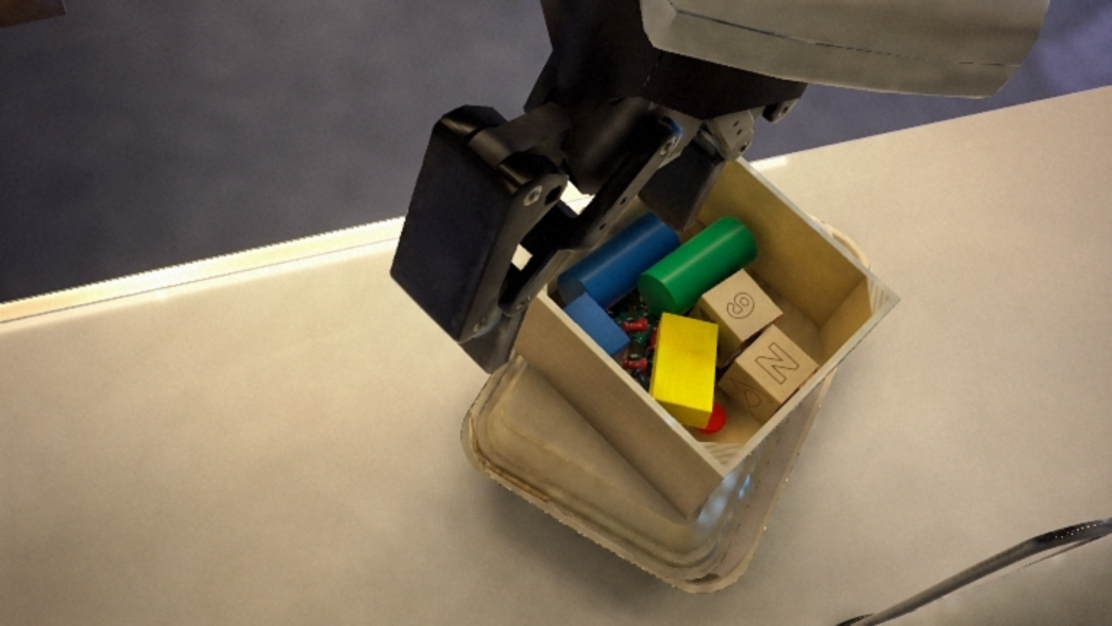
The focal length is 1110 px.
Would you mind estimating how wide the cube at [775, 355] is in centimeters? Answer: 4.0cm
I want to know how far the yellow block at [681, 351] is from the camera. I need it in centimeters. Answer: 51.6cm
